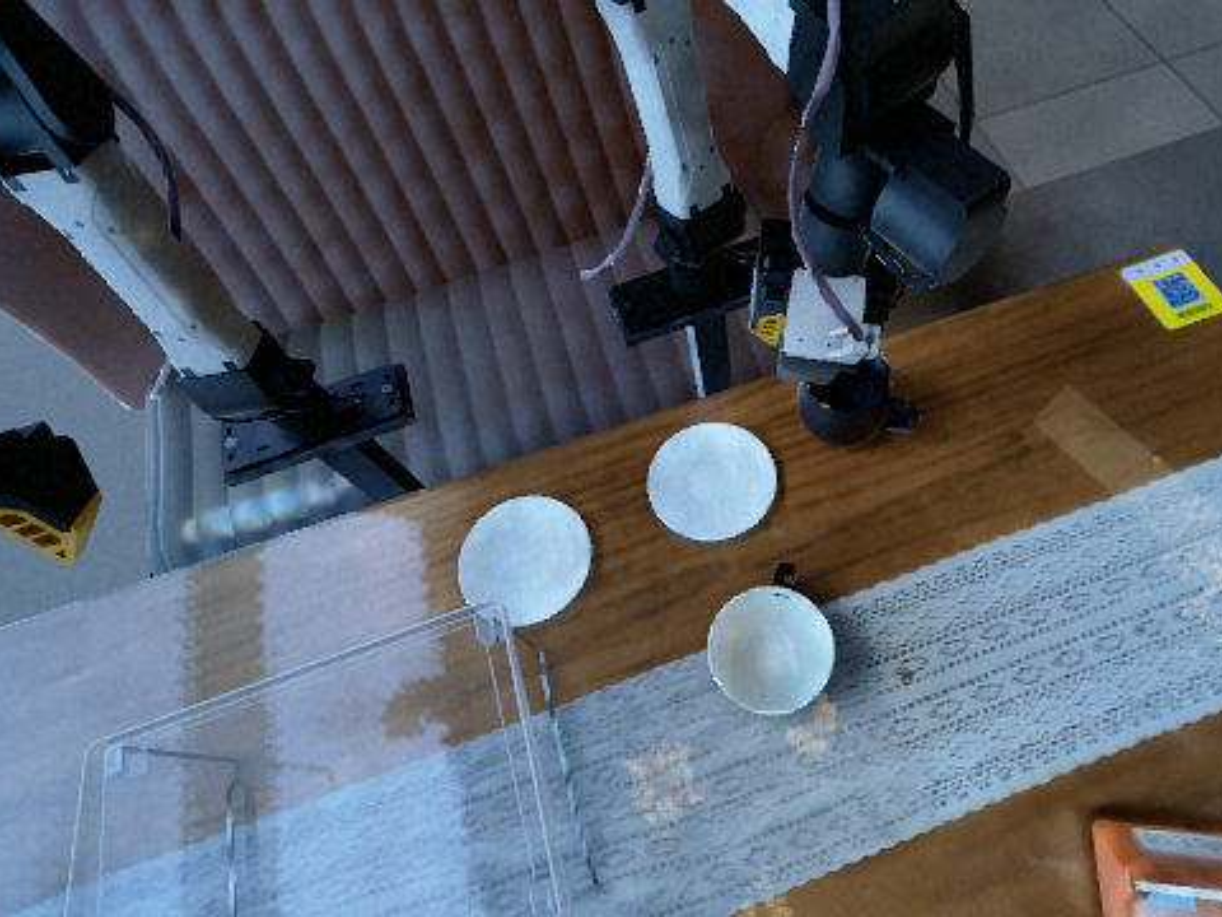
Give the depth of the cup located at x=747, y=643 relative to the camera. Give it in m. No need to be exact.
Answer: It's 0.65 m away.
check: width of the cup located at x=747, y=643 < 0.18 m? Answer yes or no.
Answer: Yes
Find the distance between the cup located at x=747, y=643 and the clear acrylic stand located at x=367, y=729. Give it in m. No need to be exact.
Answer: Roughly 0.31 m.
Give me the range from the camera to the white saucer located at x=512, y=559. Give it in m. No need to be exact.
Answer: Close to 0.71 m.
